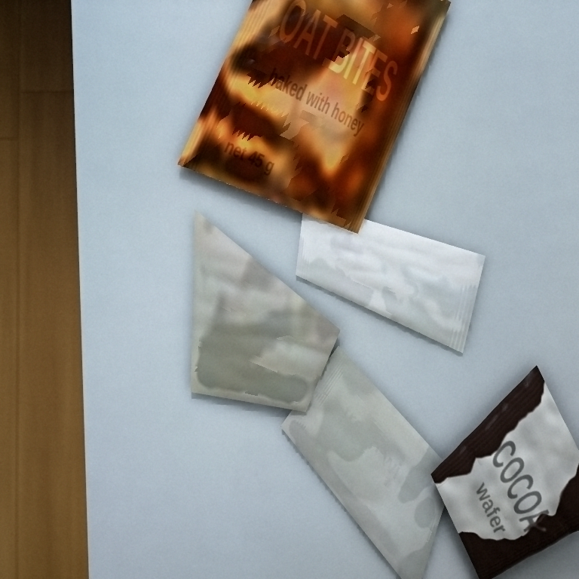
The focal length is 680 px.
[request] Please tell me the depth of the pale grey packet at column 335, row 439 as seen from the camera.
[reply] 44.8 centimetres
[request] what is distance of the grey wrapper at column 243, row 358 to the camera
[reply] 45.0 centimetres
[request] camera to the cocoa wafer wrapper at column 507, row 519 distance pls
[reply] 43.8 centimetres
